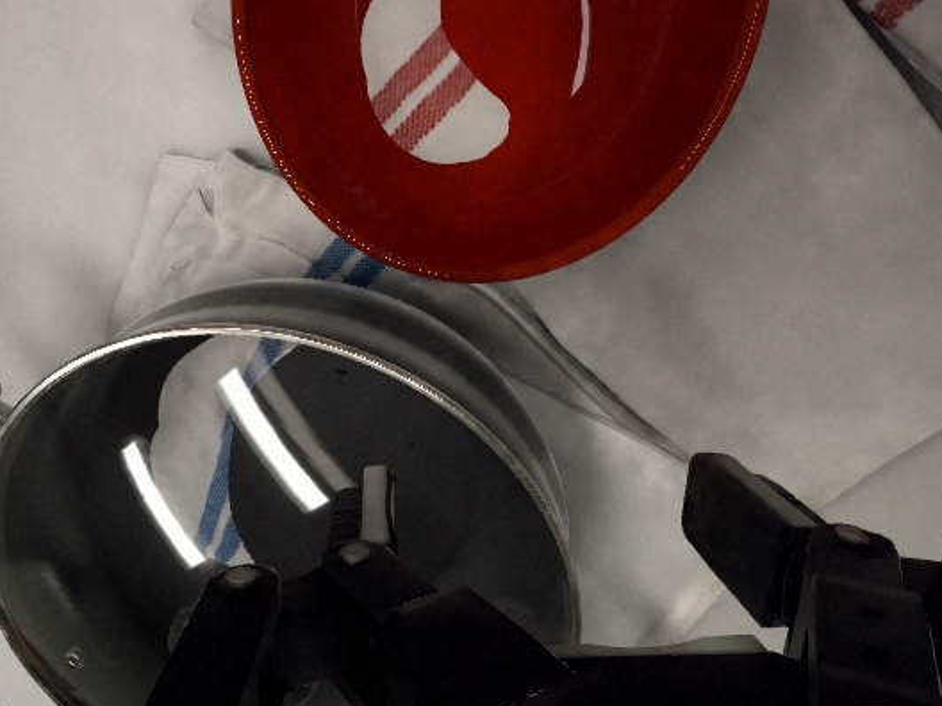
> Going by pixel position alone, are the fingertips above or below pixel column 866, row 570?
above
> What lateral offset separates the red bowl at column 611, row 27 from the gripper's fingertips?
right 4.7 centimetres
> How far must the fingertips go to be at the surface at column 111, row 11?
~26.4 centimetres
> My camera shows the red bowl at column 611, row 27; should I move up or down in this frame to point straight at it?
up
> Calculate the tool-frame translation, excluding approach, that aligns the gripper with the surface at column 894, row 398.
right 18.5 centimetres, then down 2.3 centimetres
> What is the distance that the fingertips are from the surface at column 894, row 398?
~23.0 centimetres
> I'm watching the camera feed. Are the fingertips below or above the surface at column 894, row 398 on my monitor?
below
